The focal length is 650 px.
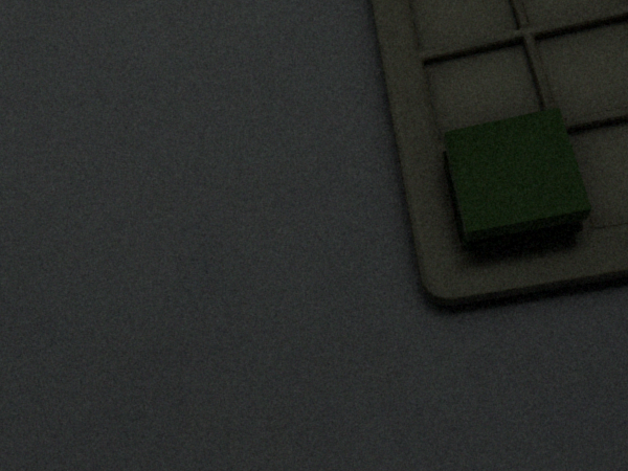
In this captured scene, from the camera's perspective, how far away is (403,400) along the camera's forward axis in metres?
0.145

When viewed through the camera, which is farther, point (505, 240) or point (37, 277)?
point (37, 277)

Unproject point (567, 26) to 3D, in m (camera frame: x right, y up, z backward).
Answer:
(0.064, 0.053, -0.163)

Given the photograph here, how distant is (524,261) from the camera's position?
5.62 inches

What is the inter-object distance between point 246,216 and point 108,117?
2.33 inches

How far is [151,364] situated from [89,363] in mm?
17

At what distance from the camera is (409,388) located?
0.145m

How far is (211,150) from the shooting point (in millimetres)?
183

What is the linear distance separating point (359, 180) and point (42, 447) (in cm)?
10.2

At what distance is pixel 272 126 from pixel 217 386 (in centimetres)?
7.2

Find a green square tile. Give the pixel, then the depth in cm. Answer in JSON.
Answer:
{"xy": [515, 174], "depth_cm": 13.7}

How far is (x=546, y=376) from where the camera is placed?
13.9cm

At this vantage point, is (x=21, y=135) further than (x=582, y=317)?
Yes

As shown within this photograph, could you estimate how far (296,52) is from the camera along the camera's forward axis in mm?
189

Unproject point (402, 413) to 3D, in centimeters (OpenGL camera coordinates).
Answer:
(1.9, -3.9, -14.4)

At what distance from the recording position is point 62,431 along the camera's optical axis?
16.2cm

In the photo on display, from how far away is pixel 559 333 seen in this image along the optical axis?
14.2cm
